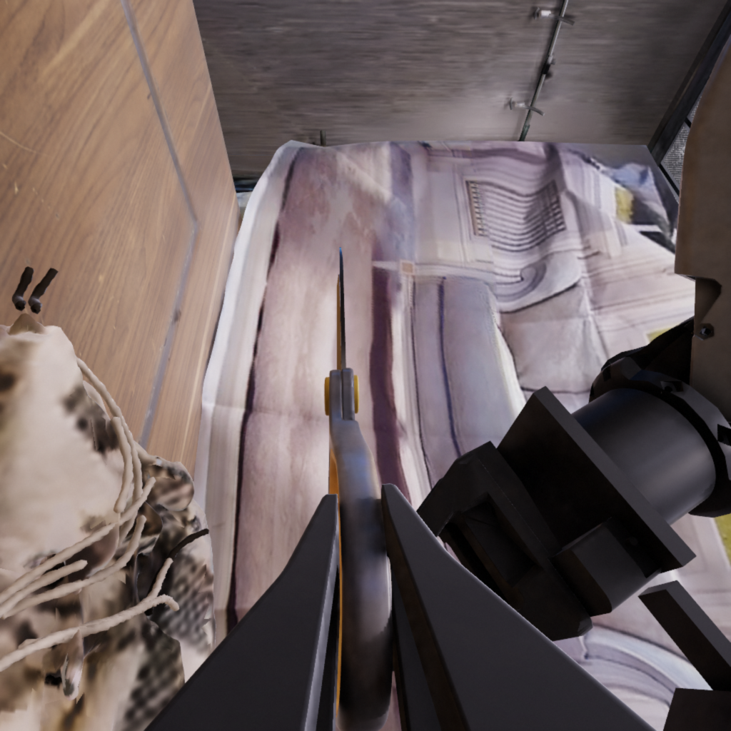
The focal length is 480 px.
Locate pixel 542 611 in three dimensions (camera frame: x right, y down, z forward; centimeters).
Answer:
(5.6, 7.9, 15.3)

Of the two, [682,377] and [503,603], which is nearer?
[503,603]

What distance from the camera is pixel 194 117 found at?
0.581 meters

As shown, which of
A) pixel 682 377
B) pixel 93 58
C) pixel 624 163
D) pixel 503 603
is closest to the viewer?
pixel 503 603

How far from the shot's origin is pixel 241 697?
5.2 centimetres

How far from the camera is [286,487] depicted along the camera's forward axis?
0.543 m

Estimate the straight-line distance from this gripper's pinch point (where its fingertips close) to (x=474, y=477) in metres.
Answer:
0.072

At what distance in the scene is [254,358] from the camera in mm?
655

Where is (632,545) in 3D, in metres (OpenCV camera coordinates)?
(0.082, 0.056, 0.147)

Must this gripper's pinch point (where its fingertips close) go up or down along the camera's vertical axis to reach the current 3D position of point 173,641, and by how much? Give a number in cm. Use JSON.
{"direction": "down", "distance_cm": 7.8}

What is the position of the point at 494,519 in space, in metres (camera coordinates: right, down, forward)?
(0.047, 0.056, 0.173)

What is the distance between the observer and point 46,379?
0.172 m

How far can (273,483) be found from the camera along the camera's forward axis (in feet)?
1.787

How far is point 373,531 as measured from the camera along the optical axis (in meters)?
0.103

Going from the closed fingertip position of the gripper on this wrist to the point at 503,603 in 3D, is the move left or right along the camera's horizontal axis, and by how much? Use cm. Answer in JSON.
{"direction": "right", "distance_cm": 2.0}

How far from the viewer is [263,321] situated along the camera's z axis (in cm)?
70.4

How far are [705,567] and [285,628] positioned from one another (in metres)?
0.727

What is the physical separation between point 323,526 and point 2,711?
4.87 inches

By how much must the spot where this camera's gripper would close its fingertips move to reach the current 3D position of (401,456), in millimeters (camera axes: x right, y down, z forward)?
(48, 84, 507)

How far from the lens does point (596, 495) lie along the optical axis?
0.520 ft

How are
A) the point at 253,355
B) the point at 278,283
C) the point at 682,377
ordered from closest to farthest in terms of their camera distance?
the point at 682,377
the point at 253,355
the point at 278,283

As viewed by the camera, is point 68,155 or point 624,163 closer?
point 68,155

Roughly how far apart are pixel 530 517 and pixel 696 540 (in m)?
0.607

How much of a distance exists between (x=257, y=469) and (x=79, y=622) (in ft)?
1.308

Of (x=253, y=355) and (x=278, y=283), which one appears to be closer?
(x=253, y=355)

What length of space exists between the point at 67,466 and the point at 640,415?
21.8 centimetres

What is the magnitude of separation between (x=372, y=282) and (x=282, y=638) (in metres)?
0.754
